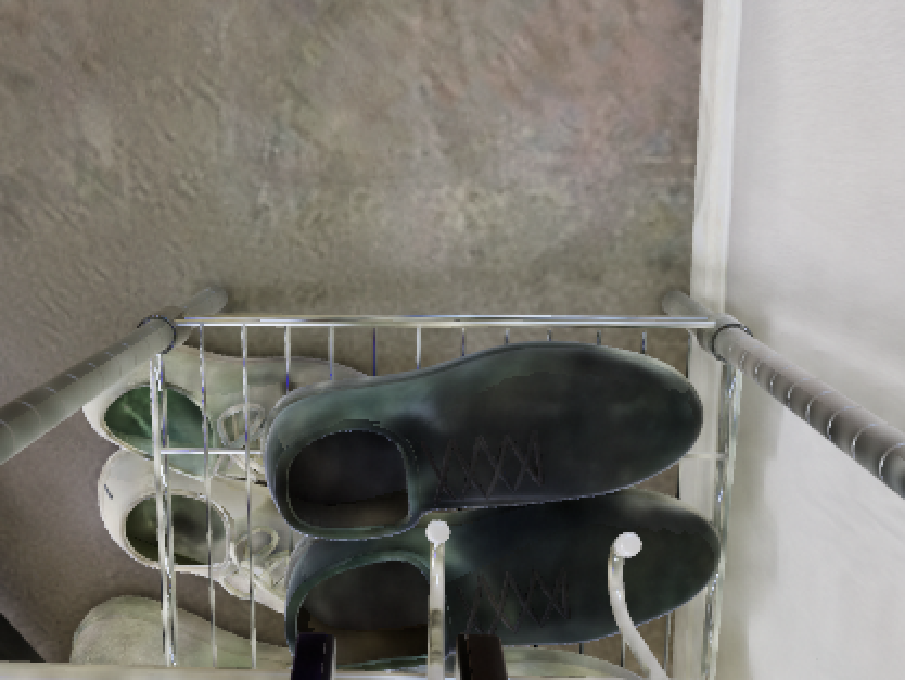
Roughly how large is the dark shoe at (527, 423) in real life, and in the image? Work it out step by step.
Actual span ≈ 27.3 cm
Endpoints: (265, 475), (696, 391)
Span in the image = √((696 − 265)² + (475 − 391)²) = 439 px
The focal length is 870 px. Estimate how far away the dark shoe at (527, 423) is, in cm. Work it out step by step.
Depth = focal length × actual span / span in the image = 870 × 27.3 / 439 = 54.1 cm
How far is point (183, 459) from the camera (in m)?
0.73
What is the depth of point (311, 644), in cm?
15.7
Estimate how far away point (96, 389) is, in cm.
46.7
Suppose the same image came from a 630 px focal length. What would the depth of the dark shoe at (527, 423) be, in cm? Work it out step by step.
Depth = focal length × actual span / span in the image = 630 × 27.3 / 439 = 39.2 cm
